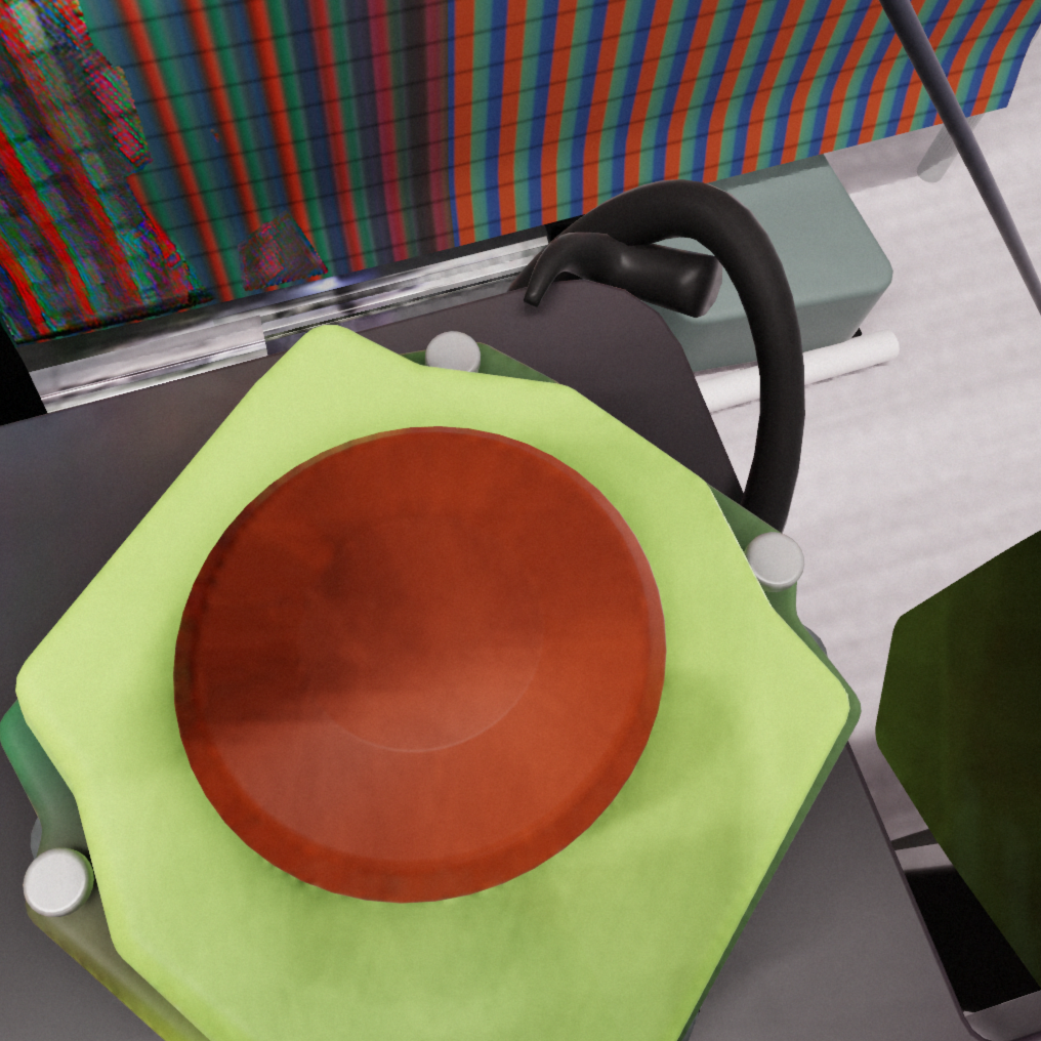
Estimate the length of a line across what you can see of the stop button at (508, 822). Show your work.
Actual size ≈ 7.6 cm
Opposite edges: (114, 553), (722, 968)
Apparent size = √((722 − 114)² + (968 − 553)²) = 736 px
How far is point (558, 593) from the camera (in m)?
0.090
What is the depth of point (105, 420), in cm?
19.6
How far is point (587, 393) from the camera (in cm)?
19.8
